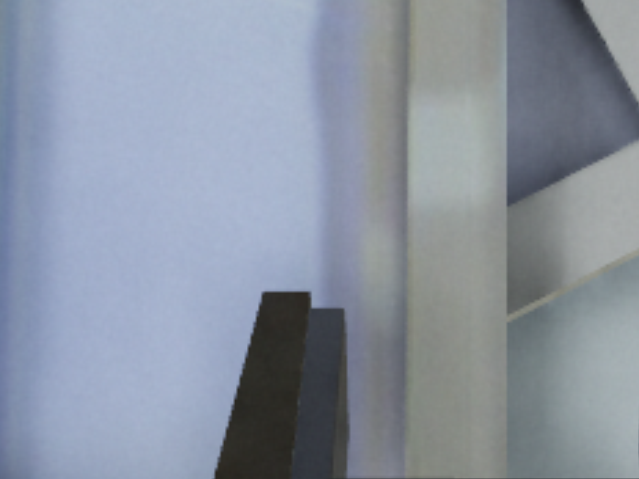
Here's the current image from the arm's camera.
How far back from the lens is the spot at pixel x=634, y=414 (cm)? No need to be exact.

About 23 cm

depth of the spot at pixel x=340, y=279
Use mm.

About 220 mm

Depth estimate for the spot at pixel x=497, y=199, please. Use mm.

About 208 mm

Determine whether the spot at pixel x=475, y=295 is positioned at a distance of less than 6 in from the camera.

No

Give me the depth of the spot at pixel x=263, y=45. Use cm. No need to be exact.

About 23 cm

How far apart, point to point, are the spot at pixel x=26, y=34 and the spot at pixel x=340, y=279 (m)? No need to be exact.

About 0.05 m

